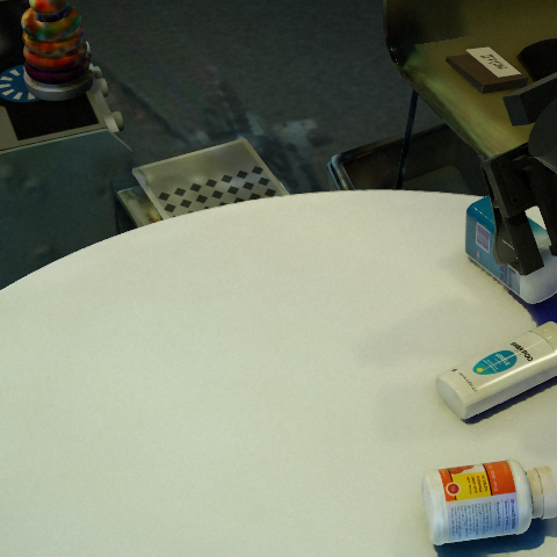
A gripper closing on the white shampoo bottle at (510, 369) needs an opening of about 4 cm.
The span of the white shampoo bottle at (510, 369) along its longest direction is 10 cm.
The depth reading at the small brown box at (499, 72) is 250 cm.
